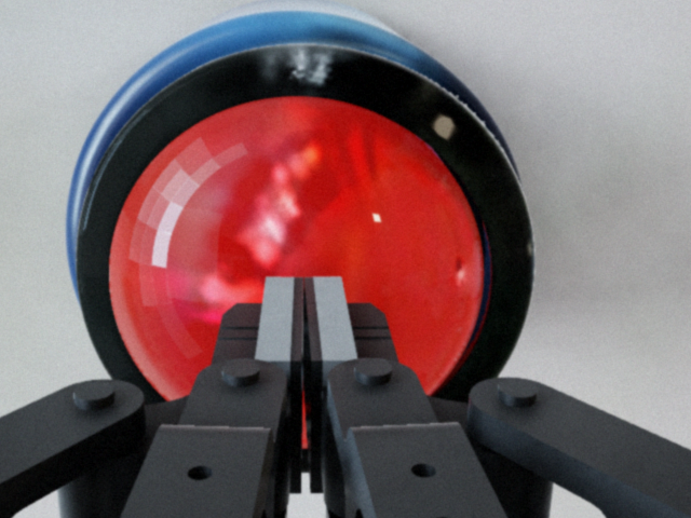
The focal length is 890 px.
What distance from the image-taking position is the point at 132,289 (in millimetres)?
178

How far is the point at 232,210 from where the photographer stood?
0.552ft

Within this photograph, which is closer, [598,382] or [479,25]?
[479,25]

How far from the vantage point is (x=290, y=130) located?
0.170 m

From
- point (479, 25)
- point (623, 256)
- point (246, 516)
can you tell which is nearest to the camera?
point (246, 516)

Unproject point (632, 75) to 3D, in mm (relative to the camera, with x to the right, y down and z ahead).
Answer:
(91, -58, 285)

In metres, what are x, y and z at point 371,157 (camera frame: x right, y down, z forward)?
(0.005, -0.020, 0.172)

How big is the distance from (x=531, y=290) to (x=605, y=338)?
129 mm

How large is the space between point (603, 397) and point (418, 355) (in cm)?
16.3

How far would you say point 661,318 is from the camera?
31.3cm

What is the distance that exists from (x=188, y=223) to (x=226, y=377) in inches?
2.42

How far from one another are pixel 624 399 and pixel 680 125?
3.94 inches

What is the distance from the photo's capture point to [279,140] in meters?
0.170

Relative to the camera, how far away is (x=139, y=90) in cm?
19.3

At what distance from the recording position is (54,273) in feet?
0.967

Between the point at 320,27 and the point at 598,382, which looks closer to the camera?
the point at 320,27

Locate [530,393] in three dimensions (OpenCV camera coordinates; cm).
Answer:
(2.3, 1.7, 11.2)

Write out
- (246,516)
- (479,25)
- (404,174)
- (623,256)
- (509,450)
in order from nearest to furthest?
1. (246,516)
2. (509,450)
3. (404,174)
4. (479,25)
5. (623,256)

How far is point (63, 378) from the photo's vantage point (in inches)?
12.10

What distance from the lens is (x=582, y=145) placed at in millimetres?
291

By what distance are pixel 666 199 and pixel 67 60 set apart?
0.199 m

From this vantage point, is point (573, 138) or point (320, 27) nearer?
point (320, 27)

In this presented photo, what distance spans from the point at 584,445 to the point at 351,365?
33 millimetres
